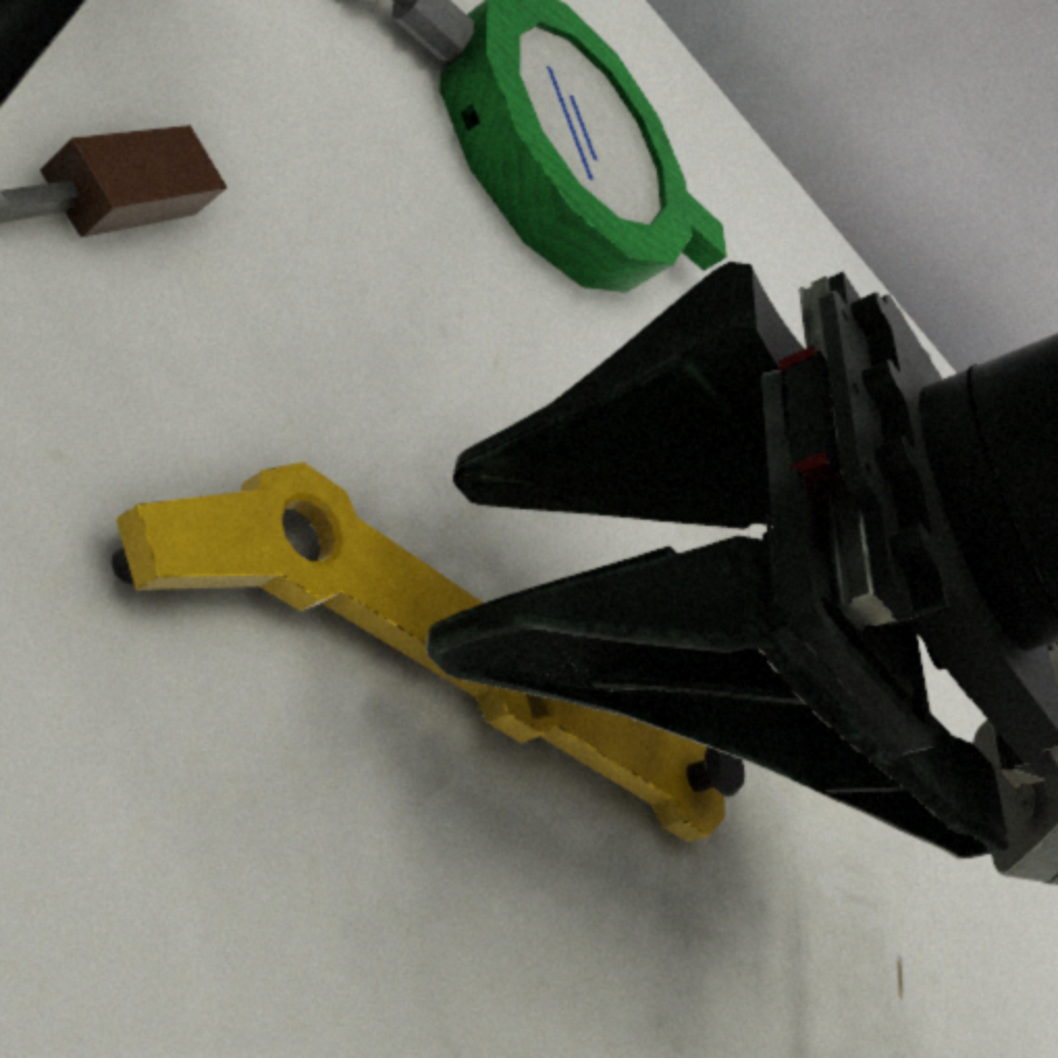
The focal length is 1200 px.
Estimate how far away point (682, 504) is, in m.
0.279
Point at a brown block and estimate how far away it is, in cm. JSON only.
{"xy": [146, 169], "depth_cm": 25.1}
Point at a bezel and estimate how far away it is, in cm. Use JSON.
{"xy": [610, 258], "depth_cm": 39.1}
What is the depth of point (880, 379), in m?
0.224
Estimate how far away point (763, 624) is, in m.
0.194
